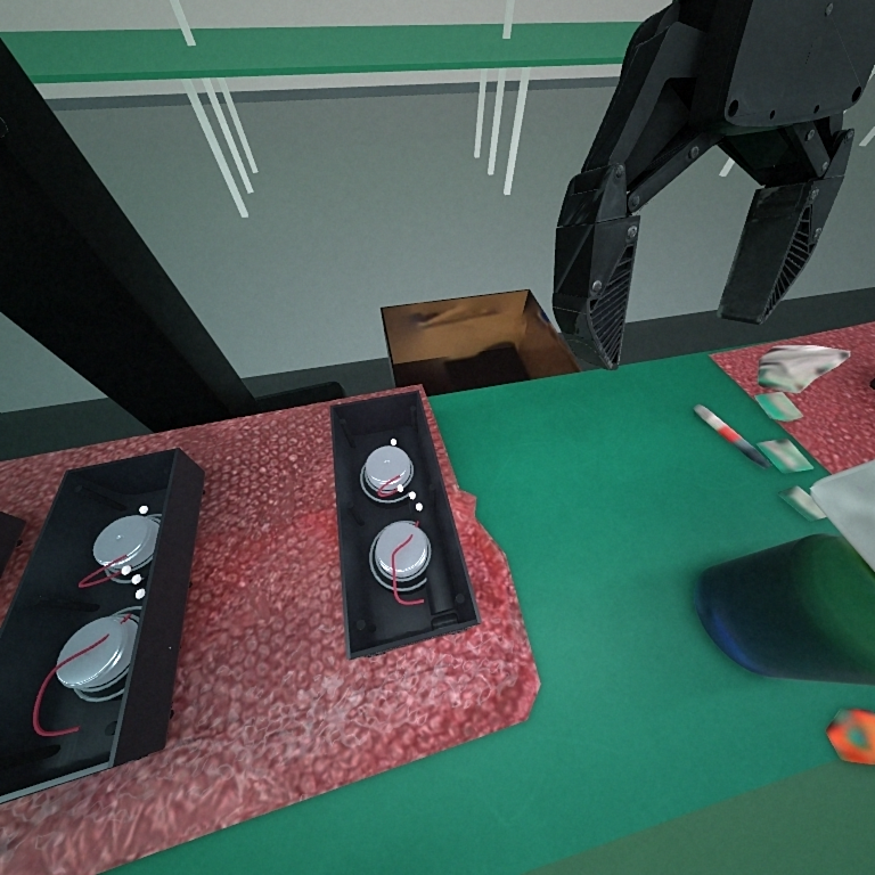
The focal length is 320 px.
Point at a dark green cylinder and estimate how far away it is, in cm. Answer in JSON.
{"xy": [804, 583], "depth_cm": 20.3}
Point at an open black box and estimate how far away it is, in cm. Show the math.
Location: (393, 531)
Endpoints: (371, 399), (414, 643)
Size in the image = sqrt((414 - 371)^2 + (643 - 399)^2) = 248 px
Physical size ≈ 22.9 cm
Depth = focal length * physical size / size in the image = 320 * 22.9 / 248 = 29.5 cm
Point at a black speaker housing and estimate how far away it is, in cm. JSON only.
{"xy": [112, 662], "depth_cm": 22.5}
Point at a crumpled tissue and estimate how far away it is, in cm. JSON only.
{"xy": [774, 368], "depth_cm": 41.4}
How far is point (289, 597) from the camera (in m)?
0.284
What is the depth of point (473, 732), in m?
0.237
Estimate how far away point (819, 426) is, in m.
0.392
